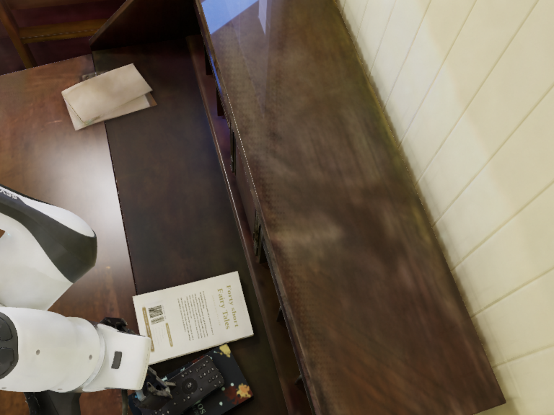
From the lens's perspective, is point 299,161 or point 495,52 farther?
point 299,161

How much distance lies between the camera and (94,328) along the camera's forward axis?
663 millimetres

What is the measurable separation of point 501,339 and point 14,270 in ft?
2.182

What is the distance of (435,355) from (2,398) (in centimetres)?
76.4

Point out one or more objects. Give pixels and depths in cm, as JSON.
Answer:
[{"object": "cream book", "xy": [223, 305], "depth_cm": 102.2}, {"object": "beige folded sheet", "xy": [126, 85], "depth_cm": 123.6}]

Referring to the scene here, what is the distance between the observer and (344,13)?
109.9cm

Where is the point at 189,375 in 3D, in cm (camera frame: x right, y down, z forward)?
(-15.1, 29.1, 93.5)

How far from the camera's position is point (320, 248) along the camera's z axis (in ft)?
2.742

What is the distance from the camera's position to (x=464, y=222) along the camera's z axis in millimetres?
811

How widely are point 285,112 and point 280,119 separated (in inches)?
0.69

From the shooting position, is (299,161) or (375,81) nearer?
(299,161)

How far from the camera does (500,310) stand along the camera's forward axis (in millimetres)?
767

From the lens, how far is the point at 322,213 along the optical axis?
86.2cm

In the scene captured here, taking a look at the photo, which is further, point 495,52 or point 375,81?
point 375,81

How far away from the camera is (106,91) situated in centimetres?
122.8

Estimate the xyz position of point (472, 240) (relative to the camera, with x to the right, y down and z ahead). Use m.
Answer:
(0.301, 0.050, 0.799)

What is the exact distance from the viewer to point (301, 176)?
88.8cm

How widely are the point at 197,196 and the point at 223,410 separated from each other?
0.436 m
